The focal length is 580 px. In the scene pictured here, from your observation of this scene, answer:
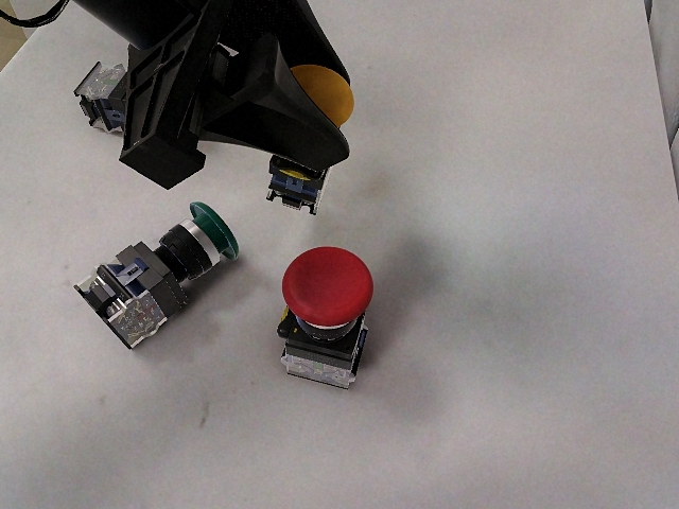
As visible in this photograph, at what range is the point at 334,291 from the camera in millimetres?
236

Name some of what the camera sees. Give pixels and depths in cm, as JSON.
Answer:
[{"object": "green button", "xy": [125, 286], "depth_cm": 28.1}, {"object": "red button", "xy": [336, 311], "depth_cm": 23.2}]

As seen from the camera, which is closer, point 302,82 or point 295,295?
point 295,295

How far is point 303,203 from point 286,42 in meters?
0.087

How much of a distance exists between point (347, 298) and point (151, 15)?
4.97 inches

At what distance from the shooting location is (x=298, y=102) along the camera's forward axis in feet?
0.745

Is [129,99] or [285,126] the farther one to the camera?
[285,126]

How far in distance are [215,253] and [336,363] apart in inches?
3.48

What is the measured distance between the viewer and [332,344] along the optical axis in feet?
0.868

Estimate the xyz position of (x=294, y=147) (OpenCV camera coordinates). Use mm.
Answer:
(-20, -47, 257)

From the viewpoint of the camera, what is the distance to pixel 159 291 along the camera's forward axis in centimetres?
28.6

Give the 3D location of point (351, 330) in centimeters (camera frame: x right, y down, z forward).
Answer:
(0.6, 3.5, 26.9)

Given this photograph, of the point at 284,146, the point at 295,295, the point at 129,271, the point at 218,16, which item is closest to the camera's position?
the point at 218,16

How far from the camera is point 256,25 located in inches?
10.23

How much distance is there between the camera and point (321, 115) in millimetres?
243

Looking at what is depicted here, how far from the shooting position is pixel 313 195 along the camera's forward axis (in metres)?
0.304

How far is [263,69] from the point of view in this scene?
0.201 m

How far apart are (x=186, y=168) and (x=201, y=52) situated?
0.127 ft
